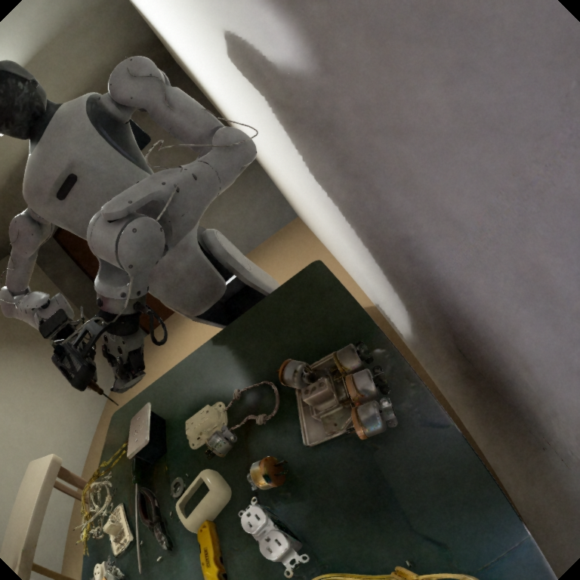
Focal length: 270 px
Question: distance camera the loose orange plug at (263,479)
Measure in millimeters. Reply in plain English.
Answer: 240 millimeters from the camera.

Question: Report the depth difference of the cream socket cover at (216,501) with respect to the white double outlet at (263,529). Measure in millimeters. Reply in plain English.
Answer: 59 millimeters more distance.

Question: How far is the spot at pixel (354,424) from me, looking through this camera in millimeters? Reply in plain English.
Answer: Depth: 232 millimeters.

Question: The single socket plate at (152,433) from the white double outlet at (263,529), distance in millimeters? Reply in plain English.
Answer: Approximately 316 millimeters.

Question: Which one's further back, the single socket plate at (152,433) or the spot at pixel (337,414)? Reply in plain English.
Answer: The single socket plate at (152,433) is further.

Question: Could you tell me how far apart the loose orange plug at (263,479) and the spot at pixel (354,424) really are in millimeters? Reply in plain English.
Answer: It's about 116 millimeters.

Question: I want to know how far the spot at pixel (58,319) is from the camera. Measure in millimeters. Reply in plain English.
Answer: Its depth is about 385 millimeters.

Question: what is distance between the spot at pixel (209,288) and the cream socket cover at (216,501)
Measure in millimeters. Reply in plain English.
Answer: Around 483 millimeters.

